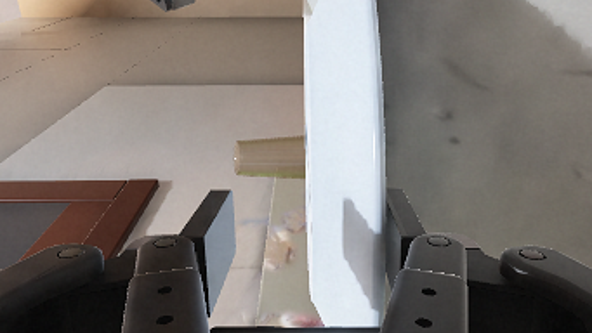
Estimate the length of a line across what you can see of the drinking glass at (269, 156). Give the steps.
Actual size ≈ 5.3 cm
Endpoints: (269, 139), (269, 176)
Apparent size = 176 − 139 = 37 px
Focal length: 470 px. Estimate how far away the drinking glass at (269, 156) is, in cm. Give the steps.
Distance = focal length × actual size ÷ apparent size = 470 × 5.3 ÷ 37 = 67.3 cm
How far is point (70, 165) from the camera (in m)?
0.815
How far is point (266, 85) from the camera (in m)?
1.250
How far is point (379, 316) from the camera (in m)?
0.133
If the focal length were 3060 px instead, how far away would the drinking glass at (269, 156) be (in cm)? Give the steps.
Distance = focal length × actual size ÷ apparent size = 3060 × 5.3 ÷ 37 = 438.3 cm
